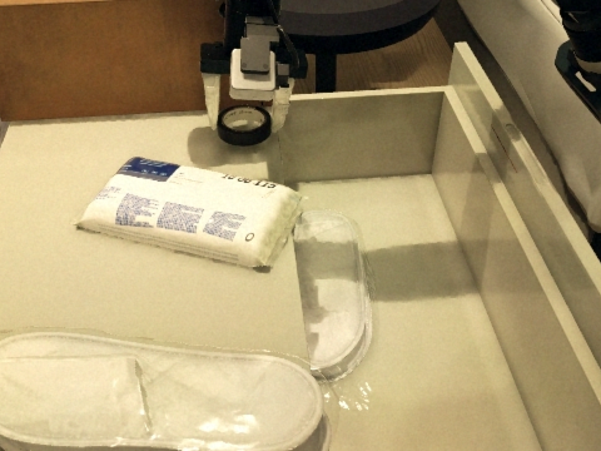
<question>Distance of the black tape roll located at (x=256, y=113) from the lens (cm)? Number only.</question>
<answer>82.7</answer>
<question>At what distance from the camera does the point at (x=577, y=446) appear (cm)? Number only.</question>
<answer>66.5</answer>
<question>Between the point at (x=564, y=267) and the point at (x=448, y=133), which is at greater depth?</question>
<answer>point at (x=448, y=133)</answer>
